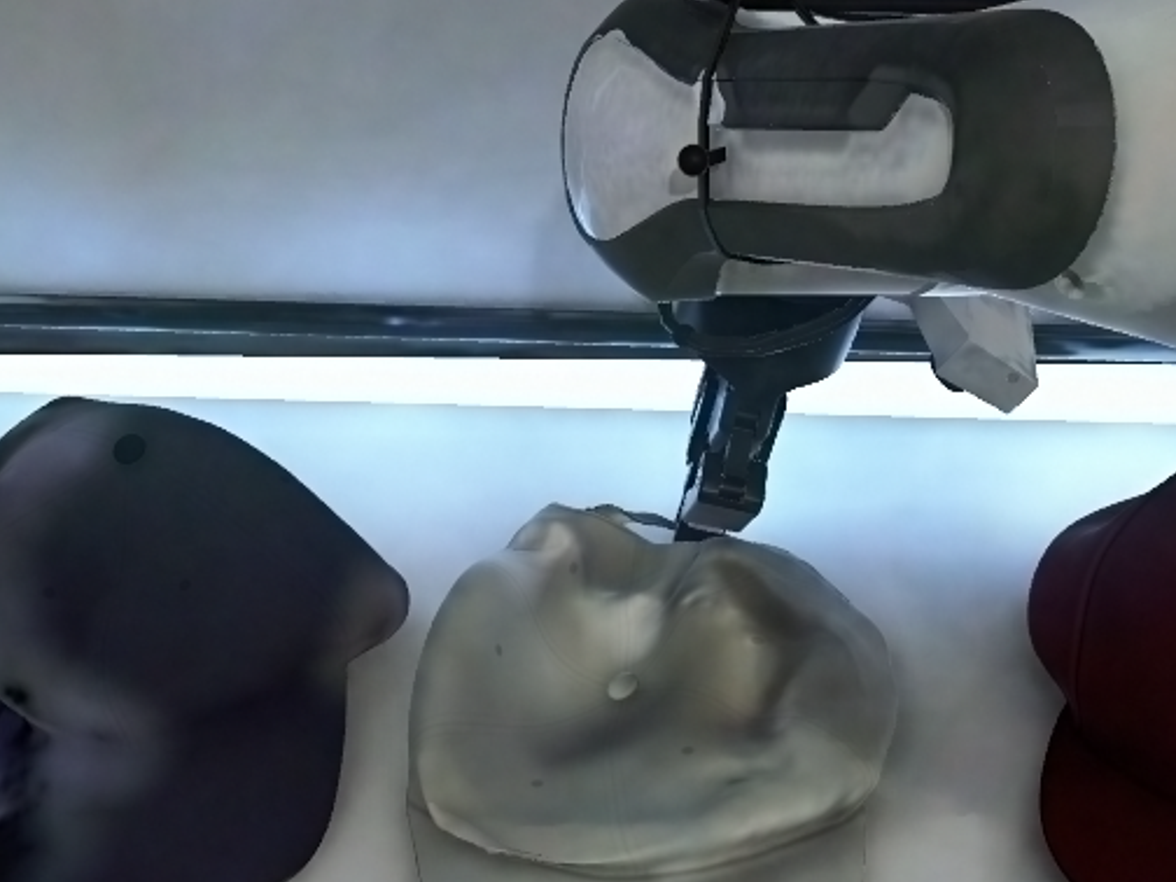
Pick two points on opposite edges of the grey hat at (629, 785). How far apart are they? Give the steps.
Actual size: about 18.4 cm
Endpoints: (408, 745), (865, 829)
Size in pixels = sqrt((865 - 408)^2 + (829 - 745)^2) = 465 px
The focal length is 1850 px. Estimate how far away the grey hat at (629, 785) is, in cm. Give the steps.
Depth = focal length * actual size / size in pixels = 1850 * 18.4 / 465 = 73.2 cm
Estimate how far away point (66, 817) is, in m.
0.727
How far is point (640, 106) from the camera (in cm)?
54.5
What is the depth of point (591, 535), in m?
0.837
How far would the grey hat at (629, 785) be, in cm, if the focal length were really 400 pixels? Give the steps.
Depth = focal length * actual size / size in pixels = 400 * 18.4 / 465 = 15.8 cm
